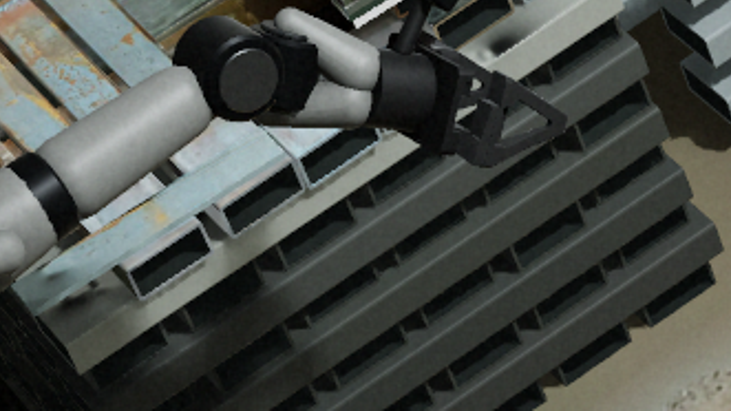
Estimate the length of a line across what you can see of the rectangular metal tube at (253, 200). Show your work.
Actual size ≈ 7.6 cm
Edge pixels: (218, 225), (298, 170)
Apparent size = √((298 − 218)² + (225 − 170)²) = 97 px
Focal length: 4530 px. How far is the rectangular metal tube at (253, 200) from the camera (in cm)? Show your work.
Distance = focal length × actual size ÷ apparent size = 4530 × 7.6 ÷ 97 = 354.9 cm
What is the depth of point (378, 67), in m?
3.21
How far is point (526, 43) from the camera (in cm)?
362.4
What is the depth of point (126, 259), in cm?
351.8
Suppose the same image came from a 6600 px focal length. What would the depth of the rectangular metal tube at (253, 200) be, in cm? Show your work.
Distance = focal length × actual size ÷ apparent size = 6600 × 7.6 ÷ 97 = 517.1 cm
